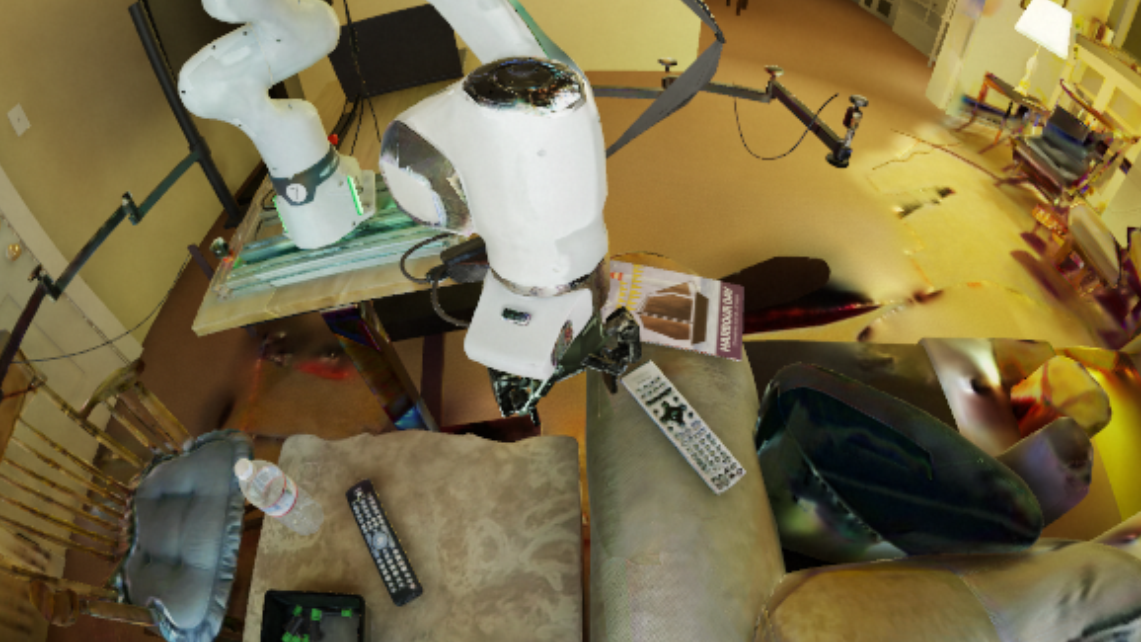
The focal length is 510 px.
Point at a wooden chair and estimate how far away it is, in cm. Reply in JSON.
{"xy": [34, 380], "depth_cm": 61.1}
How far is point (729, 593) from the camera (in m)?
0.508
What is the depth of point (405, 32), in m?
1.049
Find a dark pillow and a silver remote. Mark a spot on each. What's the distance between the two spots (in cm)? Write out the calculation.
Dark pillow: pixel (834, 496), depth: about 61.9 cm
Silver remote: pixel (707, 465), depth: about 57.6 cm
Gap in the image plane: about 19.9 cm
Depth gap = 61.9 - 57.6 = 4.3 cm
Distance = sqrt(gap in the image plane^2 + depth gap^2) = sqrt(19.9^2 + 4.3^2) = 20.4 cm
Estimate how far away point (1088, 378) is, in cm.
68.6
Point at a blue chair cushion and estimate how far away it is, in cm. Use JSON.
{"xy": [192, 528], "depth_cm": 77.6}
